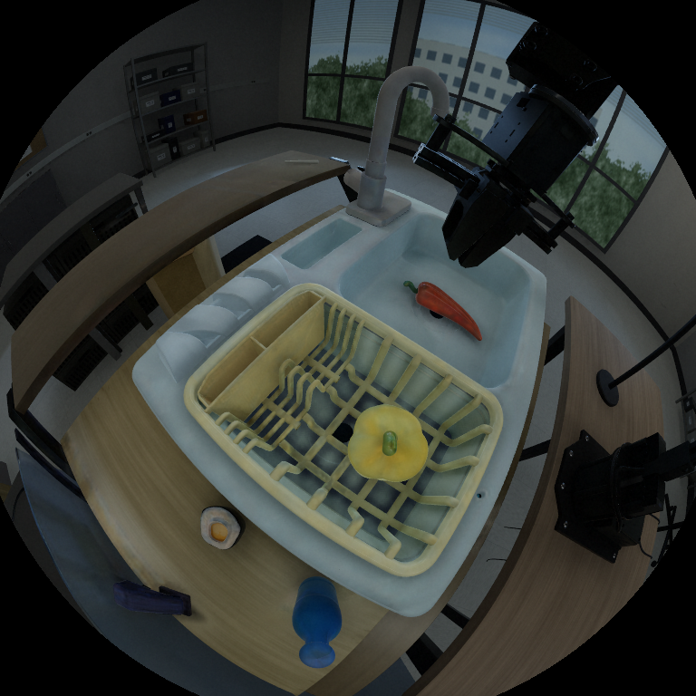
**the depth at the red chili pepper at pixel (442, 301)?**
26 centimetres.

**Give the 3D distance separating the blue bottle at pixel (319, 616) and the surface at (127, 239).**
It's about 43 centimetres.

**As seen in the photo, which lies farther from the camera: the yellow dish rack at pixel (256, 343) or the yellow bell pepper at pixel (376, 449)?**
The yellow dish rack.

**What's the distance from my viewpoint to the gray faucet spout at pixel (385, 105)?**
About 16 centimetres from the camera.

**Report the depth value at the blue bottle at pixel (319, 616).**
I'd estimate 9 centimetres.

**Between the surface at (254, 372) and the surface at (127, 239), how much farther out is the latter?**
Looks like 8 centimetres.

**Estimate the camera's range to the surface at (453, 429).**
That's 20 centimetres.

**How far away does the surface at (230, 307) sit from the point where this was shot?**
The depth is 18 centimetres.

